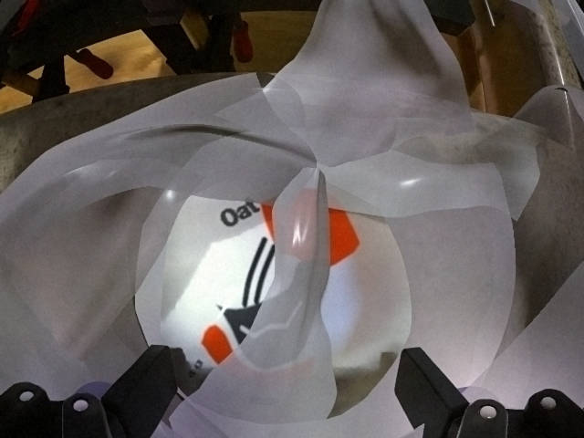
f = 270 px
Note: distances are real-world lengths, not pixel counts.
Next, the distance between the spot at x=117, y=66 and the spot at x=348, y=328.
approximately 57.1 in
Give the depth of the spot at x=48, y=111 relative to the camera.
approximately 4.7 in
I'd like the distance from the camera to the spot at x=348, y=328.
approximately 4.2 in
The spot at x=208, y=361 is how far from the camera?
approximately 3.7 in
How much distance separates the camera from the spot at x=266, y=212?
approximately 4.0 in
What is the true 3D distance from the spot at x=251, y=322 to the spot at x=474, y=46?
approximately 17.8 in
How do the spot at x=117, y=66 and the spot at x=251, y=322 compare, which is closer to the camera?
the spot at x=251, y=322
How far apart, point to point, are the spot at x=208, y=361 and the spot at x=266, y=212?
approximately 2.6 in
